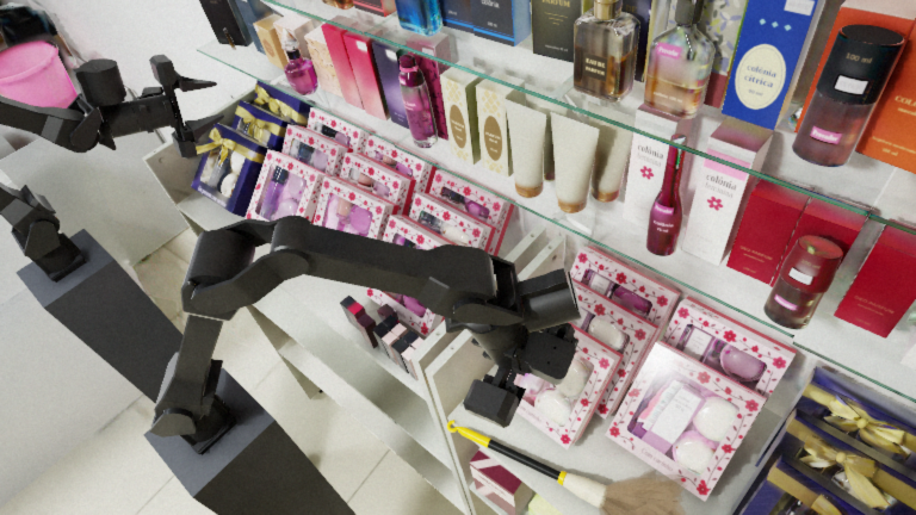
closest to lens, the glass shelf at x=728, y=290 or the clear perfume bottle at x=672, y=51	clear perfume bottle
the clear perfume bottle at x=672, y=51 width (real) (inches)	2.5
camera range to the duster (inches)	30.6
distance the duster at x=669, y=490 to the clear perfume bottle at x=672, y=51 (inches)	22.4
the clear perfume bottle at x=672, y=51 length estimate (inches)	3.8
